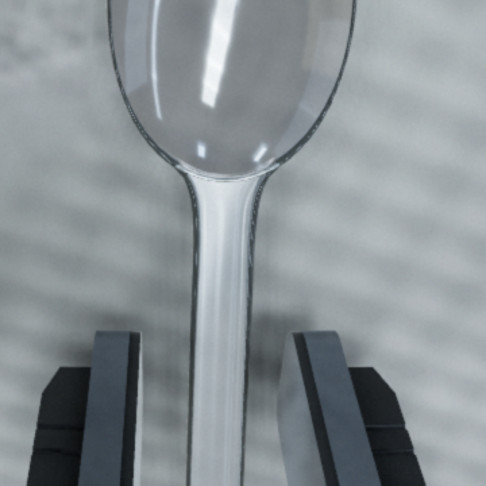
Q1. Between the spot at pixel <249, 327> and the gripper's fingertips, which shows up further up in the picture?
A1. The spot at pixel <249, 327> is further up in the picture.

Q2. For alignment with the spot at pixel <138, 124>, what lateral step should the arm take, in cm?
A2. 1.1 cm left.

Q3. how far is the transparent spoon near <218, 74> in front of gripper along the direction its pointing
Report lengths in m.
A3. Around 0.018 m to go.

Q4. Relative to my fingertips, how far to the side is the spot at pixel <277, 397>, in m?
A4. Around 0.011 m right.

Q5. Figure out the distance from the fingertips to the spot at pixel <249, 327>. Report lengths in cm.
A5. It's 1.3 cm.

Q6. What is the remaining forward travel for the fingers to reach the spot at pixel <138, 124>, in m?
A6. About 0.012 m along the axis.

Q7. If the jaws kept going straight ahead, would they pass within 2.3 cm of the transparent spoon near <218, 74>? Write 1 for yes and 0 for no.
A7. 0

